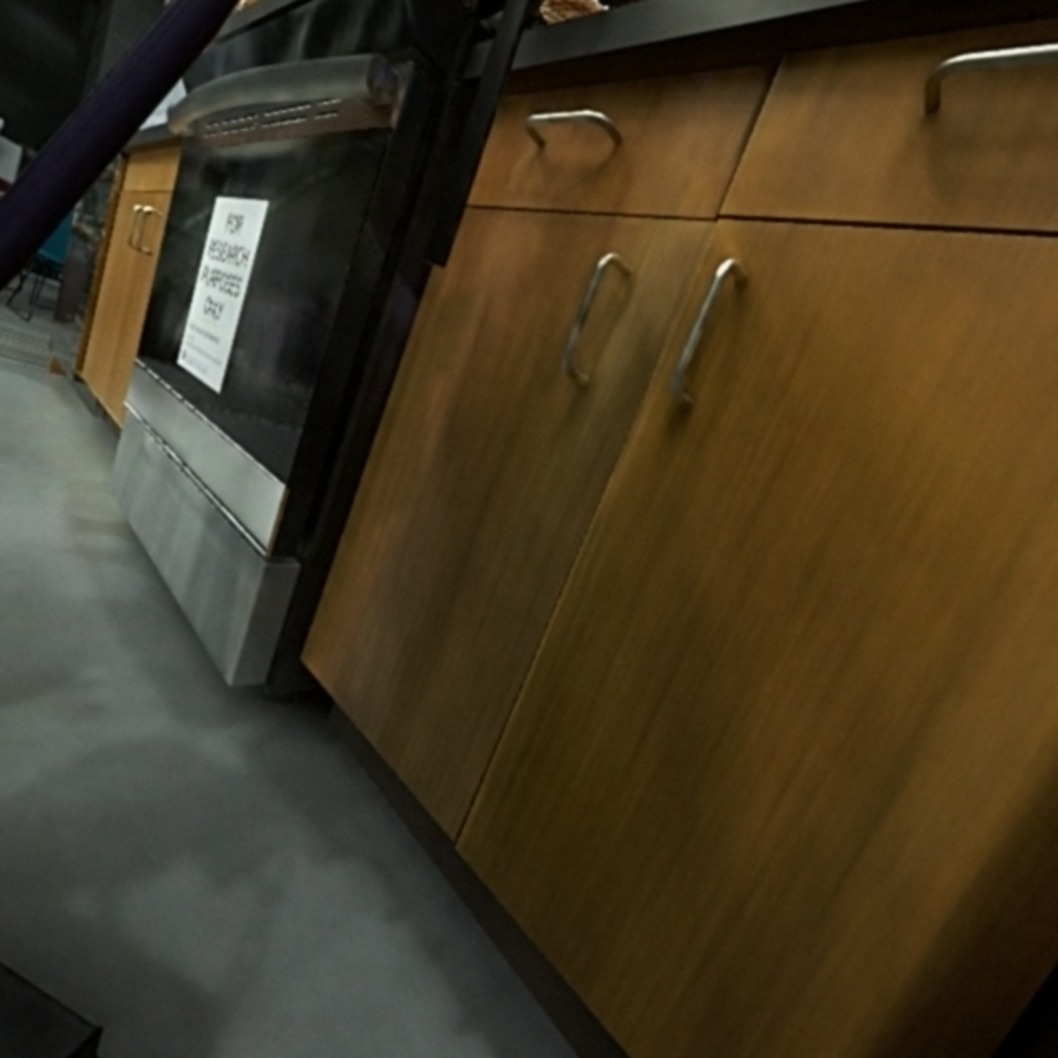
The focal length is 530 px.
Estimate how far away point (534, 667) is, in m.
0.474
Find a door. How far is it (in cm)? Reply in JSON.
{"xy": [802, 578], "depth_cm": 35.0}
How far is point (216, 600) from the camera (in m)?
0.735
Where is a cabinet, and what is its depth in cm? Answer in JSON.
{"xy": [446, 655], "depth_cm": 55.0}
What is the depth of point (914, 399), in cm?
32.1
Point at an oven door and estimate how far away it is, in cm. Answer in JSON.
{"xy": [293, 166], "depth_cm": 69.3}
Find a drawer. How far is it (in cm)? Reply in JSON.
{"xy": [973, 141], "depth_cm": 31.3}
